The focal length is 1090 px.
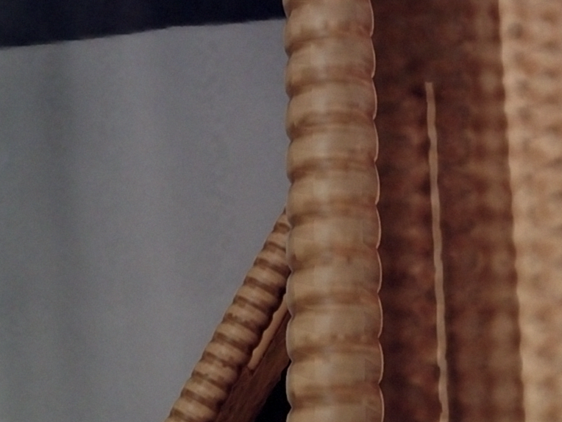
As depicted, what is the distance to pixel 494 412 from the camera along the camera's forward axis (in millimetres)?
274

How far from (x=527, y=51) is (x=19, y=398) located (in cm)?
22.9

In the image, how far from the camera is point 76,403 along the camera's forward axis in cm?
40.8

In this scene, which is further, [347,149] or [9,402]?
[9,402]

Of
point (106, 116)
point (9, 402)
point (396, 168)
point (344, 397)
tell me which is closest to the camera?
point (344, 397)

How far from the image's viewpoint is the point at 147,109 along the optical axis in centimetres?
43.8

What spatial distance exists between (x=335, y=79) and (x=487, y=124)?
0.442ft

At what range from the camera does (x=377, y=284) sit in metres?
0.165

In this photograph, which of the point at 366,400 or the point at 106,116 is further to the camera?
the point at 106,116

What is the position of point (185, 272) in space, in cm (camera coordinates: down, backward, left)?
(2.4, -42.1, 3.7)

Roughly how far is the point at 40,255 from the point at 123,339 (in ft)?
0.153

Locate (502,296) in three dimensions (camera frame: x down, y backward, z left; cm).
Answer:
(2.2, -28.2, -5.7)

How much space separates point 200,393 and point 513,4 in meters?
0.137

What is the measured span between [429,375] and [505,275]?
0.109 feet

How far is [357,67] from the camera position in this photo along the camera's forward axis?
17.1cm

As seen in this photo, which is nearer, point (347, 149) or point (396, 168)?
point (347, 149)

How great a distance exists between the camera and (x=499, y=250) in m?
0.285

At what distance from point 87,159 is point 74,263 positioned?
1.67 inches

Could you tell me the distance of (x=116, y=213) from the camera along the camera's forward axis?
427 mm

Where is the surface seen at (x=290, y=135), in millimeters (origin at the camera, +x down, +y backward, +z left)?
(-12, -172, -1)

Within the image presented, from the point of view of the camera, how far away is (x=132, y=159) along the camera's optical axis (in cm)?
43.3

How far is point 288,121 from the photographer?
0.566 ft

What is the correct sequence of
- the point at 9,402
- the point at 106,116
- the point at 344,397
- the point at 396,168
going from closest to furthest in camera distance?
1. the point at 344,397
2. the point at 396,168
3. the point at 9,402
4. the point at 106,116
